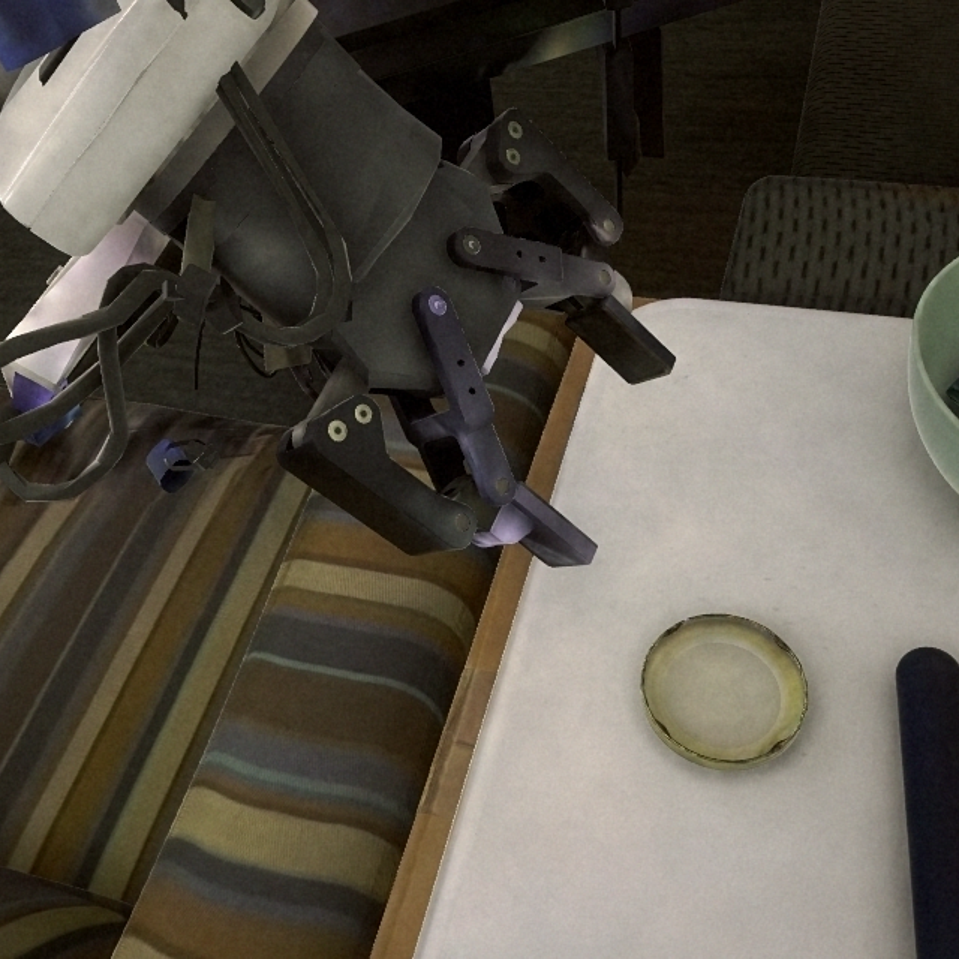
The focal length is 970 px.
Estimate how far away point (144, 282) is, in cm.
22.7
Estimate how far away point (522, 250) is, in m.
0.305
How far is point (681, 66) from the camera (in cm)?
185.2
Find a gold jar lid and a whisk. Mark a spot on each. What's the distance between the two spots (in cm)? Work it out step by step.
Gold jar lid: pixel (718, 685), depth ≈ 40.8 cm
Whisk: pixel (946, 784), depth ≈ 34.5 cm
Difference across the image ≈ 6.7 cm
Depth difference = 40.8 - 34.5 = 6.3 cm
Total distance = √(difference across the image² + depth difference²) = √(6.7² + 6.3²) = 9.2 cm
